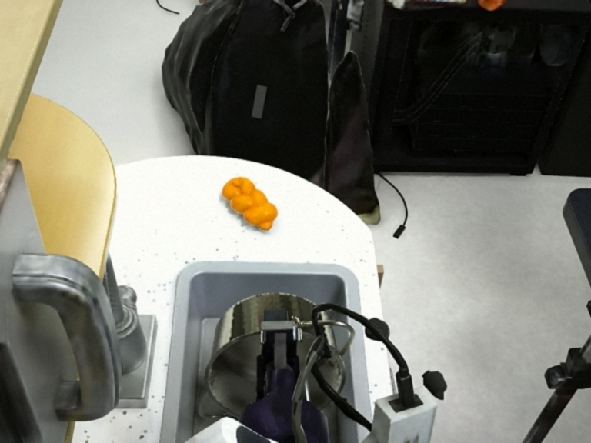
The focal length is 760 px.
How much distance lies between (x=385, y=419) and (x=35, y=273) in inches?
10.81

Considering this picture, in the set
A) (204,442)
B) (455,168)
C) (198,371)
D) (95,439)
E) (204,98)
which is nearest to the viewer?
(204,442)

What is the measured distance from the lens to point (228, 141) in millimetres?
1558

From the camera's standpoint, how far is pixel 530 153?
68.90 inches

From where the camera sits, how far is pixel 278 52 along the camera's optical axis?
4.976 feet

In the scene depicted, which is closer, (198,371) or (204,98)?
(198,371)

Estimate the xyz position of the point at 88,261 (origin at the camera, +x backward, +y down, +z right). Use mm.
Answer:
(-476, 25, -129)

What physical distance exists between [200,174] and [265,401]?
0.397 m

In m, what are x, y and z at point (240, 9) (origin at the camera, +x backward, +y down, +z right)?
(-1.491, -0.416, -0.108)

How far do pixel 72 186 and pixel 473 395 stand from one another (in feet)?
3.341

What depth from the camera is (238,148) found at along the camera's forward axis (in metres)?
1.568

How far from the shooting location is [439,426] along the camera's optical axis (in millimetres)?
1310

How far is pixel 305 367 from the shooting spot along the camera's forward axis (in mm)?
503

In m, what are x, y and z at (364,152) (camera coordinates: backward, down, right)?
(-1.554, -0.142, 0.142)

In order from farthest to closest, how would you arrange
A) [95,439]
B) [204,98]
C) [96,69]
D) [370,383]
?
1. [96,69]
2. [204,98]
3. [370,383]
4. [95,439]

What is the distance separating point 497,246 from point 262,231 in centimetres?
91.0

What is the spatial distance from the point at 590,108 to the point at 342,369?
1170 mm

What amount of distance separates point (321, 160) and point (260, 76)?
0.704 ft

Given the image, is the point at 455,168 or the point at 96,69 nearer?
the point at 455,168

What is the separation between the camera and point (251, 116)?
1536 millimetres

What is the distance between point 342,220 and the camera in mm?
852

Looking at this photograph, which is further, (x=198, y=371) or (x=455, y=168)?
(x=455, y=168)

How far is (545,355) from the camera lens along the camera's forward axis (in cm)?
142.3
